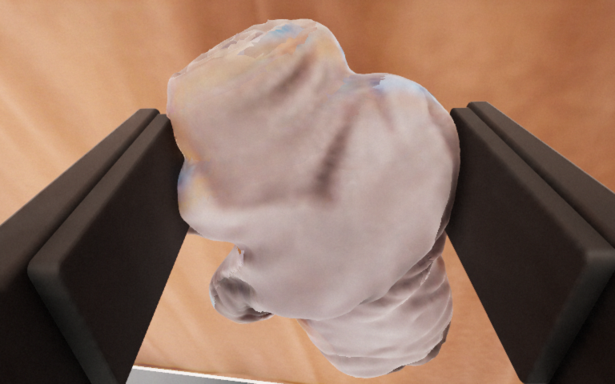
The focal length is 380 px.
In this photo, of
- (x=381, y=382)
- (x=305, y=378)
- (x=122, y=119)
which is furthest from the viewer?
(x=305, y=378)

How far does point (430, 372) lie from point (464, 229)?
27.3cm

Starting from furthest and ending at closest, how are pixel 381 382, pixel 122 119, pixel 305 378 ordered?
1. pixel 305 378
2. pixel 381 382
3. pixel 122 119

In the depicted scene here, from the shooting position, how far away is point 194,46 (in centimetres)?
14.1

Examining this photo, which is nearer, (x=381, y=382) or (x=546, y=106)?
(x=546, y=106)

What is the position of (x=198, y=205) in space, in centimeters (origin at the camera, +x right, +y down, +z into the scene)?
(-1.9, 0.2, 6.6)

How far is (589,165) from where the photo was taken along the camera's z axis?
0.147 meters

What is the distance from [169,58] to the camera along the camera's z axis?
0.481ft

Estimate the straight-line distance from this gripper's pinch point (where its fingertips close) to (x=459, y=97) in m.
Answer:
0.086

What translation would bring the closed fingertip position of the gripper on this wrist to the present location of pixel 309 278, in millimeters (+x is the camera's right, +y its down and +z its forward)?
(-1, 21, -13)

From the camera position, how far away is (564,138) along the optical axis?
0.141 m

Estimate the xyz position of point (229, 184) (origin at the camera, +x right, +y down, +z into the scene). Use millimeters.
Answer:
(-13, -1, 63)

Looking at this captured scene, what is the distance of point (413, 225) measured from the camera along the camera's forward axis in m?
0.060

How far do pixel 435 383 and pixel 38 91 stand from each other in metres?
0.329

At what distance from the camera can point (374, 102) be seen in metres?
0.061

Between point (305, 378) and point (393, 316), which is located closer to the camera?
point (393, 316)

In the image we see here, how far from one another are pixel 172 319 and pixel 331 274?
28.5cm

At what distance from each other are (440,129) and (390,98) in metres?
0.011

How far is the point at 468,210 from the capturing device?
63mm

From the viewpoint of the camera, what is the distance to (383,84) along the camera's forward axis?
0.063 metres

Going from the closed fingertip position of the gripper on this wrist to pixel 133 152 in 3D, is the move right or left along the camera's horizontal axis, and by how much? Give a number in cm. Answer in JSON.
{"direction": "left", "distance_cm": 2.7}

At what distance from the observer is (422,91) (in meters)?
0.068

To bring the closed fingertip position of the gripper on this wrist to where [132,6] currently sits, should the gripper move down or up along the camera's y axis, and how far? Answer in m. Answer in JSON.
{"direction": "up", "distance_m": 0.060}

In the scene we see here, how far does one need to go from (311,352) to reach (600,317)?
0.954 feet

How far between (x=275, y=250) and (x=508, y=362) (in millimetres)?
266

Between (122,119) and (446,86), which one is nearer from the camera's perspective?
(446,86)

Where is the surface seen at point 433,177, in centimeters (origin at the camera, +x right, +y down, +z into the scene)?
(2.0, -0.2, 6.1)
